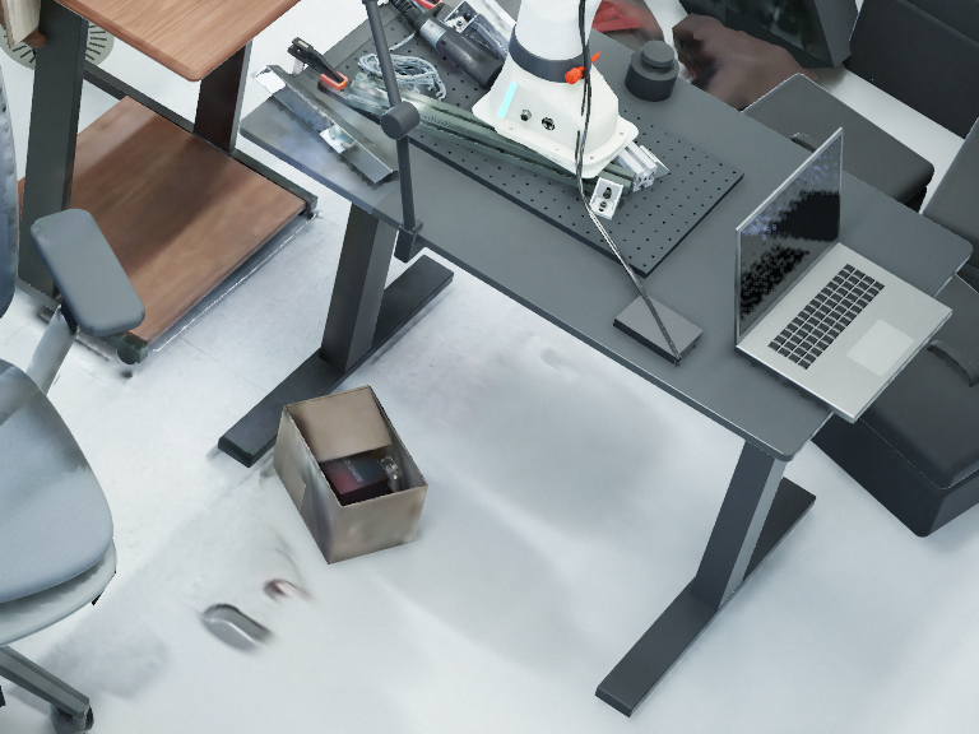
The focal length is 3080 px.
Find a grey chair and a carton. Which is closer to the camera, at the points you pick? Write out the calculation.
Grey chair: pixel (80, 561), depth ~ 425.2 cm
Carton: pixel (365, 530), depth ~ 501.7 cm
Depths: 425.2 < 501.7
Closer: grey chair
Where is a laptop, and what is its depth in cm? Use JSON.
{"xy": [792, 321], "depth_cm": 458.0}
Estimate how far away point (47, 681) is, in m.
4.644
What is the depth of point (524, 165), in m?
4.706
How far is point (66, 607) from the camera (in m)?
4.264
